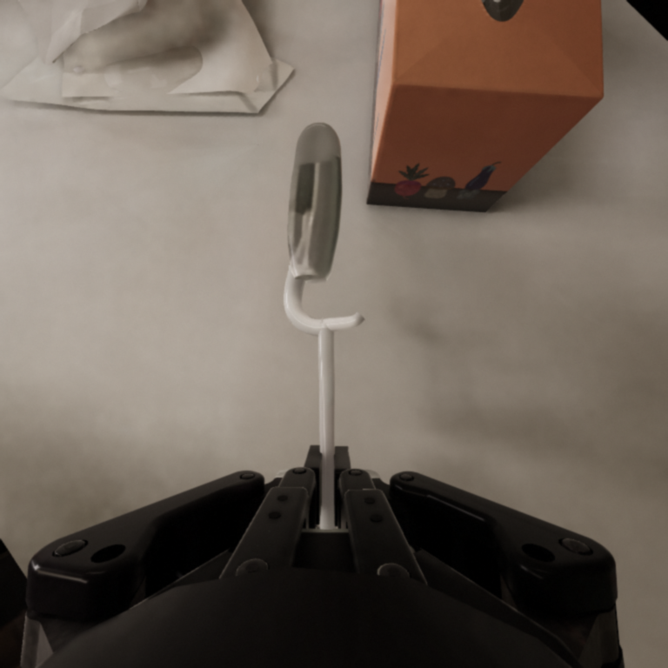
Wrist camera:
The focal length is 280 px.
- approach-axis distance from the gripper tips to the tissue at (156, 78): 0.098 metres.
- the tissue at (156, 78) left-right relation to gripper: Left.
